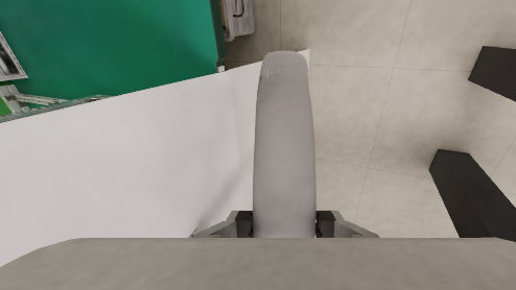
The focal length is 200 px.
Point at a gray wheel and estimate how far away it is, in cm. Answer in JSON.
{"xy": [287, 184], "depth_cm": 12.4}
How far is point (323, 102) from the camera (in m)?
1.203
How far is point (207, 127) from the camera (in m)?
0.389
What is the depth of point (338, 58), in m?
1.065
